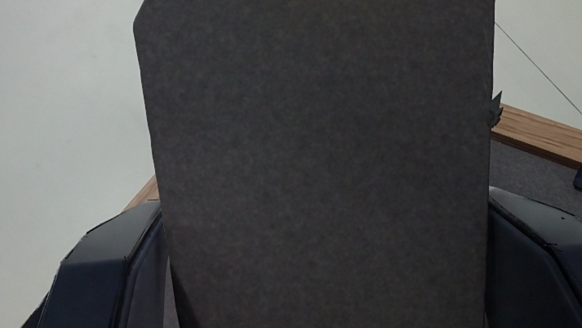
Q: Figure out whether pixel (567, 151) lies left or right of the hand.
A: Should be right.
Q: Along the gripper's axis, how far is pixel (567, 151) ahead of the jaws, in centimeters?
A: 4.3 centimeters ahead.
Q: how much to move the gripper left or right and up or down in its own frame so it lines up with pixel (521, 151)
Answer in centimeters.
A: To center pixel (521, 151) on the tool axis, the gripper moves 4.9 centimeters to the right and 1.8 centimeters down.
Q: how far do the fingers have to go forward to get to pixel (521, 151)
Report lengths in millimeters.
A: Pixel (521, 151) is 45 millimeters ahead.
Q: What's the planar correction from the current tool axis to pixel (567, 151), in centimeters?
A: The gripper should go 5.8 centimeters to the right and 1.6 centimeters down.
